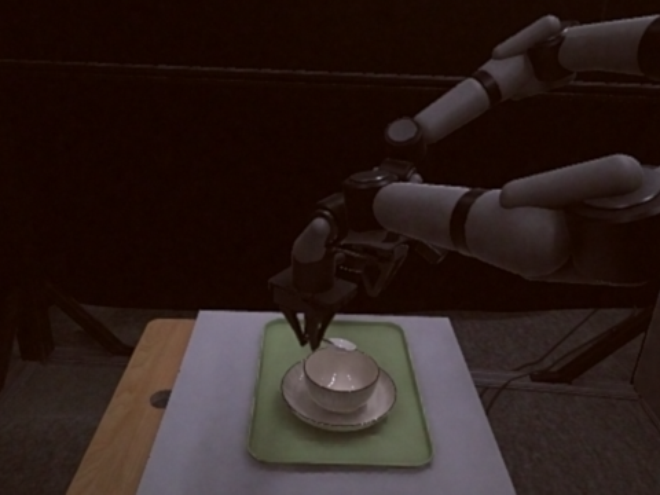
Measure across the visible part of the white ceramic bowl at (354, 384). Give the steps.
Real size ~ 10.7 cm
Edges: (304, 380), (376, 383)
Size in pixels = sqrt((376 - 304)**2 + (383 - 380)**2) = 72 px
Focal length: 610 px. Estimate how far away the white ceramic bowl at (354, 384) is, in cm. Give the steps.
Depth = focal length * real size / size in pixels = 610 * 10.7 / 72 = 90.7 cm
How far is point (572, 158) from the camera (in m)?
2.207
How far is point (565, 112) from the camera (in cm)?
212.3
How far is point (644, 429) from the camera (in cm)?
184.1
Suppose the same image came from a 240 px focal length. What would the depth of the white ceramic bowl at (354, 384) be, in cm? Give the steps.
Depth = focal length * real size / size in pixels = 240 * 10.7 / 72 = 35.7 cm
